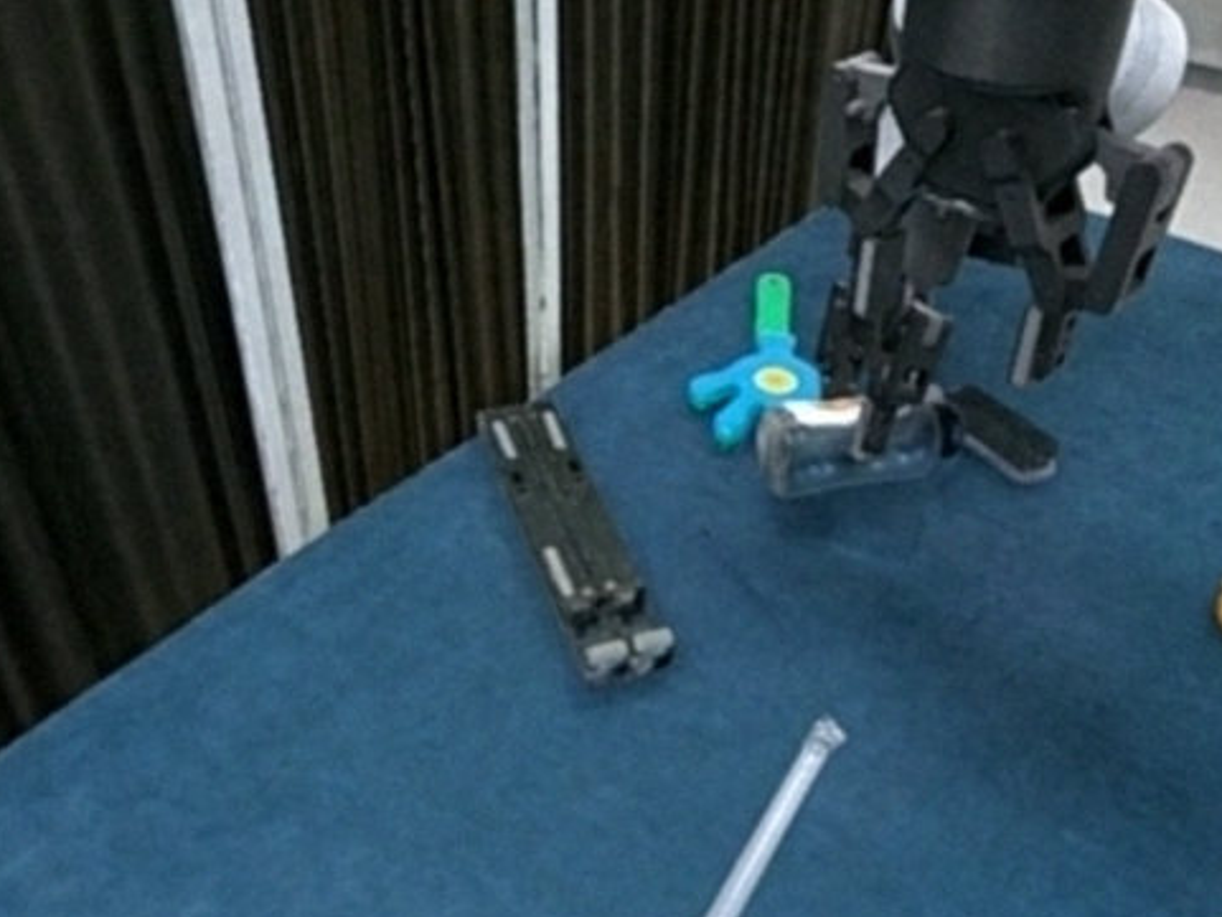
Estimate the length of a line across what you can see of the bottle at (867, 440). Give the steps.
True span: about 12.1 cm
Opposite edges: (757, 454), (939, 431)
Span in the image = sqrt((939 - 757)^2 + (454 - 431)^2) = 183 px
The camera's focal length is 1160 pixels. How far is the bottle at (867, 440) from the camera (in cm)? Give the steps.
Distance = focal length * true span / span in the image = 1160 * 12.1 / 183 = 76.7 cm
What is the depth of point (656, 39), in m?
1.469
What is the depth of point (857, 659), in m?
0.721
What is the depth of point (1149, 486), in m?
0.861
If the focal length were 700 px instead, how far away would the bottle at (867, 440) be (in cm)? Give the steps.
Distance = focal length * true span / span in the image = 700 * 12.1 / 183 = 46.3 cm
